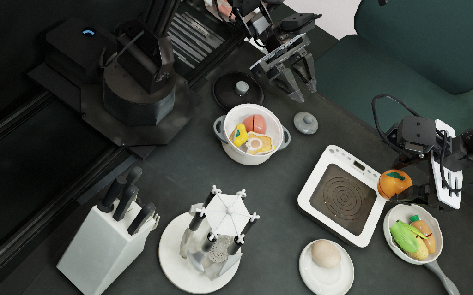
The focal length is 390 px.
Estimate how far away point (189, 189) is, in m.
0.718
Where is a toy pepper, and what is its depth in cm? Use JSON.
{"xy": [239, 133], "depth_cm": 73.7}
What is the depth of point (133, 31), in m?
0.618
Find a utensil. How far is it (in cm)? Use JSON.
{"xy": [197, 258], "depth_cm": 58.0}
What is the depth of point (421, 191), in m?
0.618
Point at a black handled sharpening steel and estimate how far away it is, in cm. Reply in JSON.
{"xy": [110, 198], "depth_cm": 51.8}
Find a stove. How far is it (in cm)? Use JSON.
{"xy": [326, 200], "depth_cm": 74.0}
